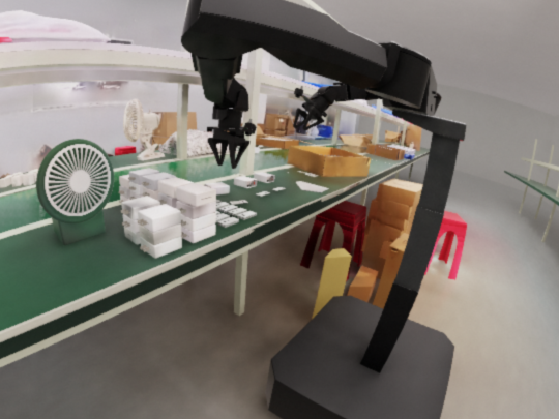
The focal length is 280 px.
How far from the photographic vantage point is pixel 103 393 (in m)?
0.77

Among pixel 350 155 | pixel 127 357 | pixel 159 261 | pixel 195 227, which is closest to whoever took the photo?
pixel 159 261

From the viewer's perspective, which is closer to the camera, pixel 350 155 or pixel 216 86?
pixel 216 86

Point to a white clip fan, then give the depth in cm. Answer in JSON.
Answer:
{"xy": [152, 120], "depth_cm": 126.3}

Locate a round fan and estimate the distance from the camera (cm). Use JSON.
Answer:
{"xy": [70, 196], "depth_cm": 43.4}

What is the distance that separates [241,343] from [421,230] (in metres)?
0.95

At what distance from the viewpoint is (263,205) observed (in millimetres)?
800

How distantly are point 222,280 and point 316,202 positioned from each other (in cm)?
101.1

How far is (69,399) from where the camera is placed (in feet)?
2.25

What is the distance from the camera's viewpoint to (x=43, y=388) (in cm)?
67.6

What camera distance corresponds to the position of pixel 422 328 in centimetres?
103.4

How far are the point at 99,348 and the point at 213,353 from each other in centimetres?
54.0

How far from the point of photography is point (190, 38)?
0.34 m

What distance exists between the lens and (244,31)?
336mm

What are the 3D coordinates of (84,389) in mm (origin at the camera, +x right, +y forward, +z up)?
(-763, 755, -714)

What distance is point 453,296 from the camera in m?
1.69

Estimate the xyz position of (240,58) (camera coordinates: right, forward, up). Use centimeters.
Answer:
(-6.2, 42.5, 25.6)

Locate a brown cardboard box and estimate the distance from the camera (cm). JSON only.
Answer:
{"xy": [351, 167], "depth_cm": 133.6}

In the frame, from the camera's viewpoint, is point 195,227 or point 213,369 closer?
point 195,227

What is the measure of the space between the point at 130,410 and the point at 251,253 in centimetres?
139.5
